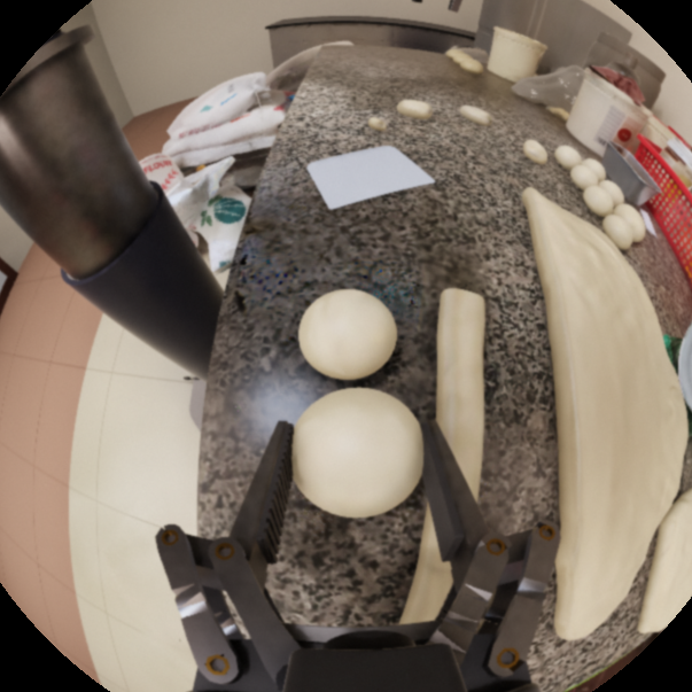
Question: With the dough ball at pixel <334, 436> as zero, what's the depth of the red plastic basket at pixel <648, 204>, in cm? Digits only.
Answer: 20.4

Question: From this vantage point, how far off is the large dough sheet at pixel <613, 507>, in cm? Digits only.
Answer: 13.8

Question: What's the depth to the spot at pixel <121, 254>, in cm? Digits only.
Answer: 25.1

